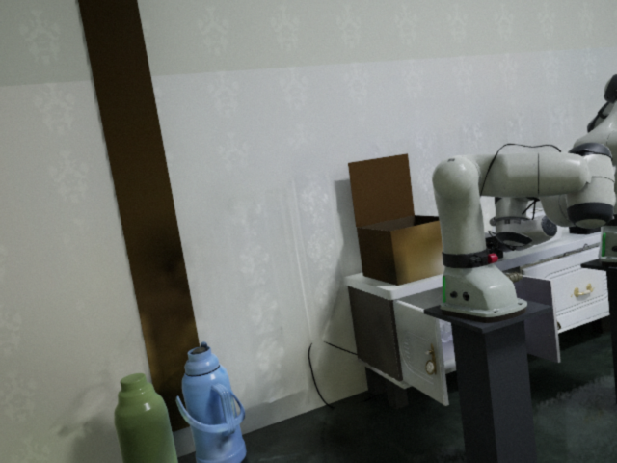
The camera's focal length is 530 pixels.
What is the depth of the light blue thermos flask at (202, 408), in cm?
159.9
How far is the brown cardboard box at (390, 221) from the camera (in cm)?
203.9
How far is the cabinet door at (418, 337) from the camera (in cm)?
169.0
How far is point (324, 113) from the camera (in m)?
1.975
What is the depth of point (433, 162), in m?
2.200
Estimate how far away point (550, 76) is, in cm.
247.2
